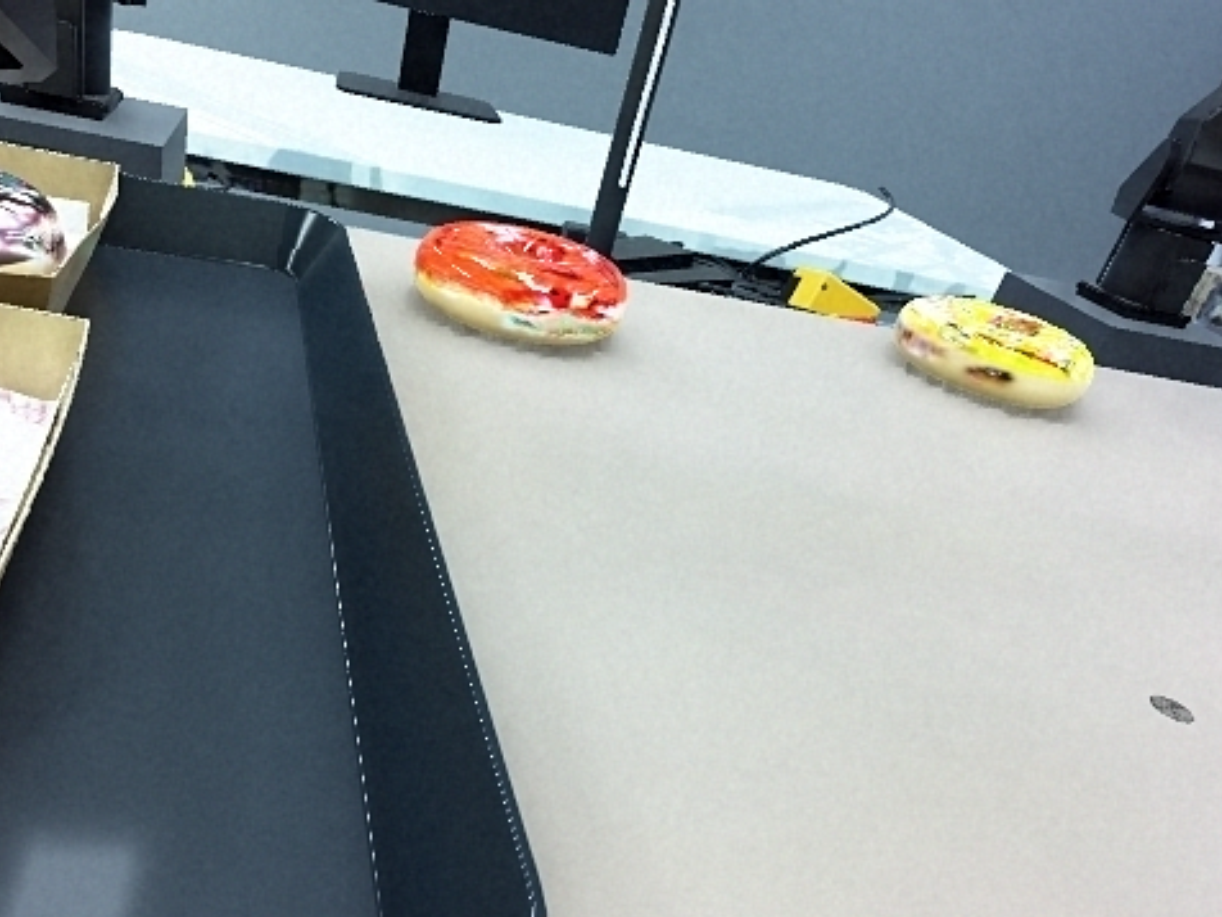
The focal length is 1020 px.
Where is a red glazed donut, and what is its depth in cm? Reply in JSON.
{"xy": [545, 281], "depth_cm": 41.1}
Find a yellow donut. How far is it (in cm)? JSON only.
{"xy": [1017, 371], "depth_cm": 48.5}
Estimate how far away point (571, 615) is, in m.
0.256
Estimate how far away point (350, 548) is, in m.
0.246
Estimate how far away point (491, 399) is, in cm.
36.8
